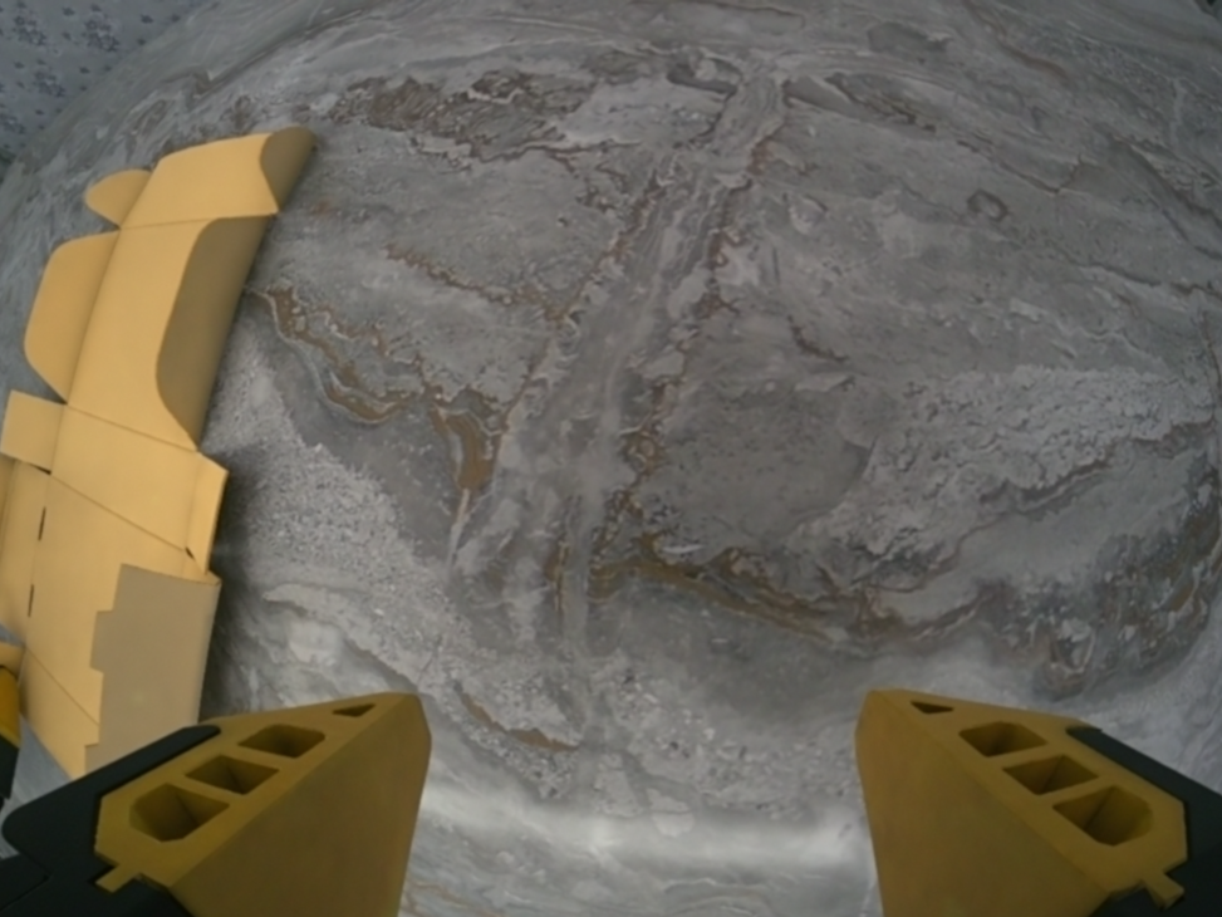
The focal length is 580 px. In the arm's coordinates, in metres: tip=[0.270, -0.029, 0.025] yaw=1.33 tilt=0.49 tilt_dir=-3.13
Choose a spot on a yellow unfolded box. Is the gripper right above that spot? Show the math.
Yellow unfolded box: pixel (101, 313)
Spot straight below the gripper: (673, 658)
Gap right in the image: about -0.295 m
Gap up in the image: about 0.140 m
Image right, in the arm's axes = (cos(yaw), sin(yaw)) = (cos(1.33), sin(1.33)) = (0.238, 0.971)
Image up, in the arm's axes = (-sin(yaw), cos(yaw)) = (-0.971, 0.238)
Move = gap right * image right + gap up * image up = -0.295 * (0.238, 0.971) + 0.140 * (-0.971, 0.238) = (-0.206, -0.253) m
Target = tip + move = (0.270, -0.029) + (-0.206, -0.253) = (0.064, -0.282) m
Length of the move = sqrt((-0.206)^2 + (-0.253)^2) = 0.326 m
Lined up (within 0.02 m)? 0.326 >= 0.02, so no
